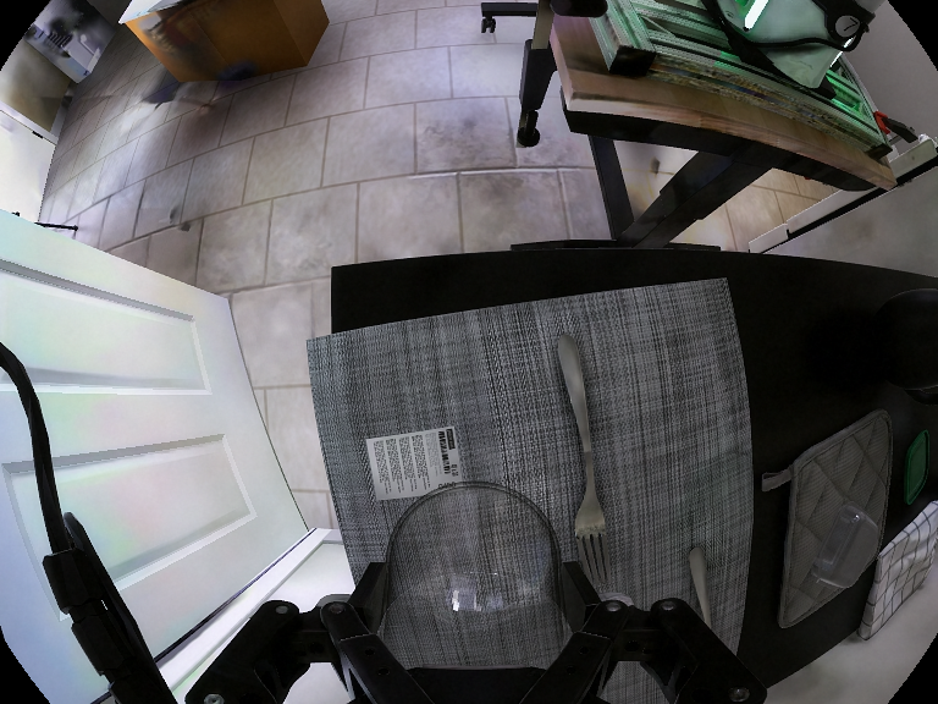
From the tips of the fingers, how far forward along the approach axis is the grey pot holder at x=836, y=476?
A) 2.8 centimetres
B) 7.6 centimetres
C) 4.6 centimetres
B
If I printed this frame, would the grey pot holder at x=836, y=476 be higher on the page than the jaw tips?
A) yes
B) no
A
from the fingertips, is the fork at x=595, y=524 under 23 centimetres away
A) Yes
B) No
A
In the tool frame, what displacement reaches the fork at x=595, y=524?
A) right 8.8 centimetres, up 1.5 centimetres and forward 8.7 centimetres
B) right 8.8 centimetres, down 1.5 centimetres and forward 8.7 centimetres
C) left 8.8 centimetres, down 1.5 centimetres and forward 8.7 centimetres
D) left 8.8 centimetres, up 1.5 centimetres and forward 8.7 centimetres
B
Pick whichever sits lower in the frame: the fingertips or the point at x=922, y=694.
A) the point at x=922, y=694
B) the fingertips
A
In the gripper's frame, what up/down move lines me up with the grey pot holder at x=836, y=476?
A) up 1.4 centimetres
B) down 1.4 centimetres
B
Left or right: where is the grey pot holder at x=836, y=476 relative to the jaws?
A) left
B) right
B
